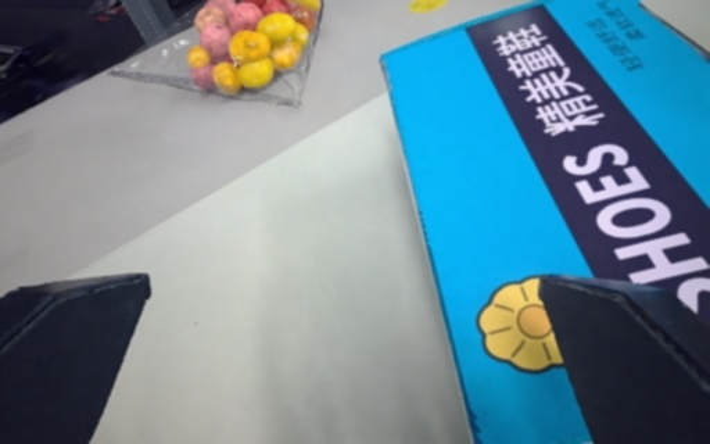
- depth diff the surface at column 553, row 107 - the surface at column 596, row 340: 13.4 cm
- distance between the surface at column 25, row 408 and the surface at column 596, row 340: 8.4 cm
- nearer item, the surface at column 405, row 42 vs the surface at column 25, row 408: the surface at column 25, row 408
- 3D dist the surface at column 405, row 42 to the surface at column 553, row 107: 31.6 cm
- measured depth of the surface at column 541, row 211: 17.6 cm
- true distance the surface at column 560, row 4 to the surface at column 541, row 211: 15.4 cm
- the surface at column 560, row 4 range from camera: 26.5 cm
